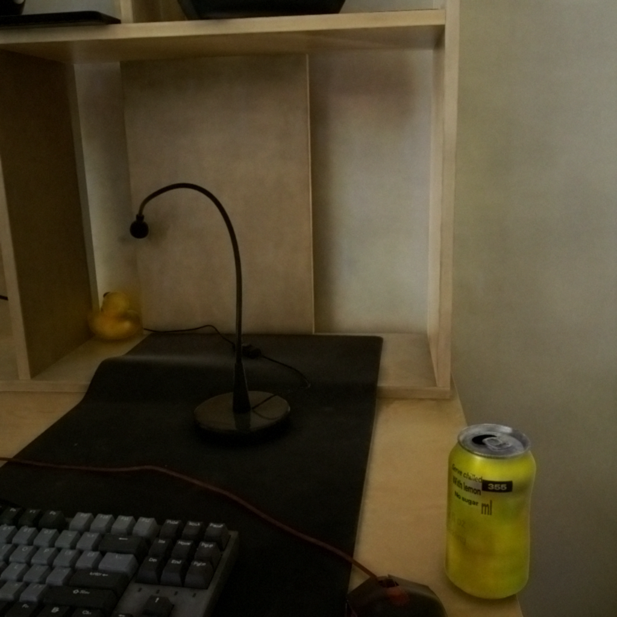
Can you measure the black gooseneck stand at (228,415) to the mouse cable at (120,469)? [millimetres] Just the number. 151
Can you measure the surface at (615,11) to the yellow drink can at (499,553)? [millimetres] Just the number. 886
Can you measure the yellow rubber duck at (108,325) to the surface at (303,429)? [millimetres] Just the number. 474
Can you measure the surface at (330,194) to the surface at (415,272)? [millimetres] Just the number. 198
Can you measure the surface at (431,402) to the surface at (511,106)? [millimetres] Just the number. 510
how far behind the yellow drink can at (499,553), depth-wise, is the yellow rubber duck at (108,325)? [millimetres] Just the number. 633
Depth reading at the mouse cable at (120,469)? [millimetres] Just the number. 709
